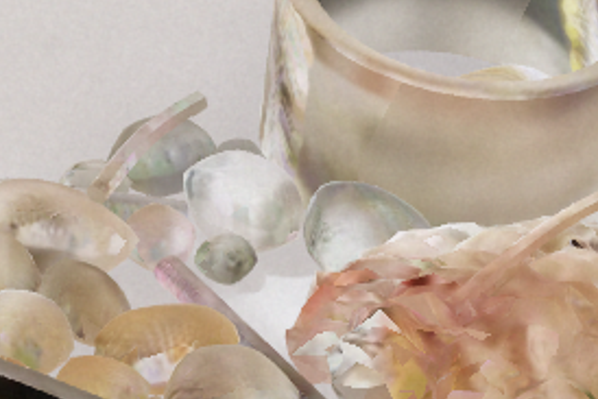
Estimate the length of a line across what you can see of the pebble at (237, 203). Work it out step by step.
Actual size ≈ 1.1 cm
Edge pixels: (194, 218), (294, 185)
Size in the image = √((294 - 194)² + (218 - 185)²) = 105 px
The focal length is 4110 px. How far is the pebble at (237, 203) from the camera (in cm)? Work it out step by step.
Distance from the camera = focal length × actual size / size in the image = 4110 × 1.1 / 105 = 43.1 cm
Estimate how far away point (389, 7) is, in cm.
46.0
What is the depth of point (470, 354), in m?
0.390
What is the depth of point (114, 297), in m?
0.410
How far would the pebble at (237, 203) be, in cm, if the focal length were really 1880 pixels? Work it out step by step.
Distance from the camera = focal length × actual size / size in the image = 1880 × 1.1 / 105 = 19.7 cm
